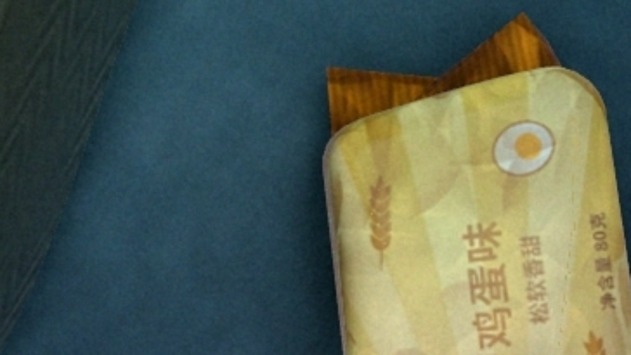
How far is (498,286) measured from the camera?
0.767 feet

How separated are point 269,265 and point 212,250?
0.043ft

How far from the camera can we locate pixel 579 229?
9.27 inches

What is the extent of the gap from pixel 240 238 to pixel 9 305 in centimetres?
5.1

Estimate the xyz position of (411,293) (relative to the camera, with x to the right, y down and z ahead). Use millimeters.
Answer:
(19, 23, 233)

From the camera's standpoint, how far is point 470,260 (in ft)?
0.768

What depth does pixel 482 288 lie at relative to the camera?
0.767 feet

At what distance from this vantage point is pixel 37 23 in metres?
0.198

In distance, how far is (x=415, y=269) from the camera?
234 millimetres

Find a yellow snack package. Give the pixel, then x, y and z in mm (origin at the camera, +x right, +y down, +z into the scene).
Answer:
[461, 168], at (29, -2, 236)

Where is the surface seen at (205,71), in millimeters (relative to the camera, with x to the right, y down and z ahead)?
(-25, -24, 269)

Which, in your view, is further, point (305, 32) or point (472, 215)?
point (305, 32)

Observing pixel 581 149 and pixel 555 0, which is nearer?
pixel 581 149

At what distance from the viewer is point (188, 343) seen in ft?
0.871

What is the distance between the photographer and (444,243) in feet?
0.769

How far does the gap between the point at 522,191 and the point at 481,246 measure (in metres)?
0.014

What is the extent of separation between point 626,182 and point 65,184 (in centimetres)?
12.5
